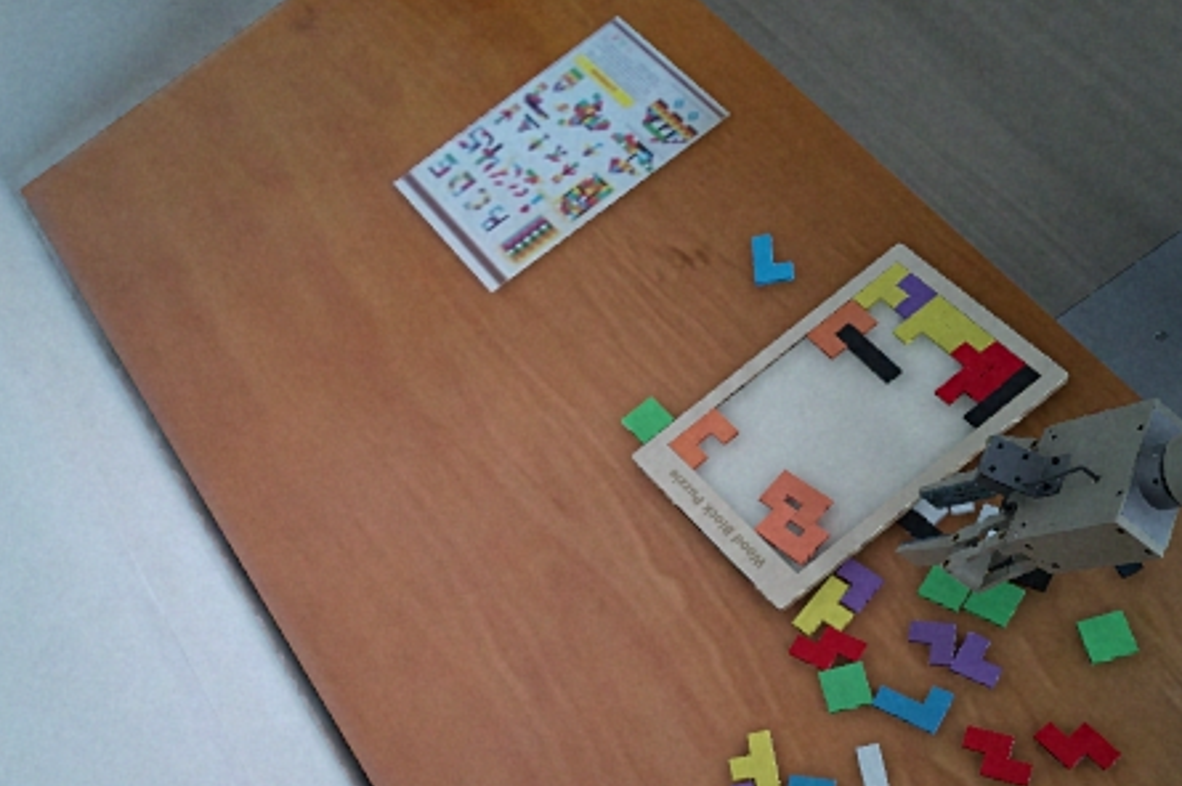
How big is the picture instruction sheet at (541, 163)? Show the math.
True span ≈ 25.1 cm
Edge pixels: (443, 237), (674, 64)
Span in pixels = √((674 - 443)² + (237 - 64)²) = 289 px
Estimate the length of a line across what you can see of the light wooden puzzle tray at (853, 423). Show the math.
True span ≈ 26.8 cm
Edge pixels: (704, 536), (985, 308)
Span in pixels = √((985 - 704)² + (536 - 308)²) = 362 px
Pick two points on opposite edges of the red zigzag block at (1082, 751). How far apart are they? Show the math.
True span ≈ 4.3 cm
Edge pixels: (1050, 722), (1103, 770)
Span in pixels = √((1103 - 1050)² + (770 - 722)²) = 72 px
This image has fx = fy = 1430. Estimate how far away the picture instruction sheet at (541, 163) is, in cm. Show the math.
Depth = focal length · true span / span in pixels = 1430 · 25.1 / 289 = 124.2 cm
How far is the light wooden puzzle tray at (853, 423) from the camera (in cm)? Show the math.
Depth = focal length · true span / span in pixels = 1430 · 26.8 / 362 = 105.9 cm
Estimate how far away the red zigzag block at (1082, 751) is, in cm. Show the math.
Depth = focal length · true span / span in pixels = 1430 · 4.3 / 72 = 85.4 cm
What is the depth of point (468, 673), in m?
1.05
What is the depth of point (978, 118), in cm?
203.5
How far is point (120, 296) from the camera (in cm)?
131.0
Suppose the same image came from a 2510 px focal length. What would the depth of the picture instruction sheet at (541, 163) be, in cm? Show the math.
Depth = focal length · true span / span in pixels = 2510 · 25.1 / 289 = 218.0 cm
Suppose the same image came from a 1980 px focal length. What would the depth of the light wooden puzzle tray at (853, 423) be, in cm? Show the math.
Depth = focal length · true span / span in pixels = 1980 · 26.8 / 362 = 146.6 cm
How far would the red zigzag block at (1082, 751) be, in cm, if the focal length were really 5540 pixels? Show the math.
Depth = focal length · true span / span in pixels = 5540 · 4.3 / 72 = 330.9 cm
